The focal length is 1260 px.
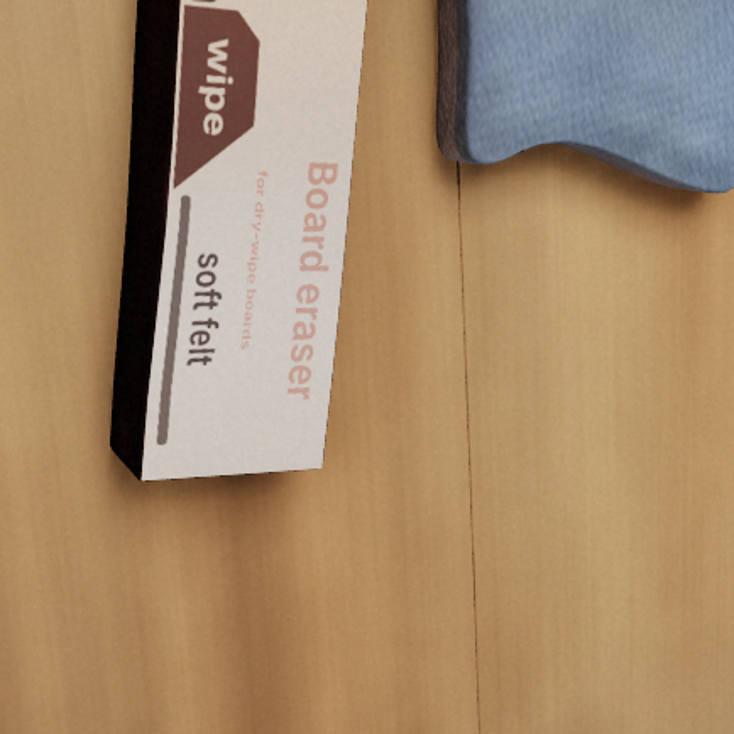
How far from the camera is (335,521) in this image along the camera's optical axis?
383mm

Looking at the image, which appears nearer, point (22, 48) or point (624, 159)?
point (22, 48)

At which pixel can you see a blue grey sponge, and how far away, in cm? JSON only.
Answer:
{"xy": [621, 76], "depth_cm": 36.8}

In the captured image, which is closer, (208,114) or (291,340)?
(208,114)

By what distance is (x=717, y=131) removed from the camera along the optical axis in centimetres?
38.7

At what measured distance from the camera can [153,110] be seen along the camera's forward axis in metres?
0.32

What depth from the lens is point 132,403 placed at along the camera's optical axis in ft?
1.07

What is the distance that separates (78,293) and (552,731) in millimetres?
226

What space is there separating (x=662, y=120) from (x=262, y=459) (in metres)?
0.16

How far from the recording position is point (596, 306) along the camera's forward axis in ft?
1.34

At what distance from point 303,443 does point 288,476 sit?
0.04m

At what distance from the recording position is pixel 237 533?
1.215 ft

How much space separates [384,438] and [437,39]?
11.9 cm

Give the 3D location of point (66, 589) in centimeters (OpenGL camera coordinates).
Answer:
(-8.4, -6.2, -35.2)

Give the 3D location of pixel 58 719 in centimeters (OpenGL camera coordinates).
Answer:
(-8.8, -10.1, -35.9)

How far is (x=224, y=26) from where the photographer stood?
0.30 meters

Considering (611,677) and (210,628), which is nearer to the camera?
(210,628)

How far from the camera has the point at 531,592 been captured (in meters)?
0.42
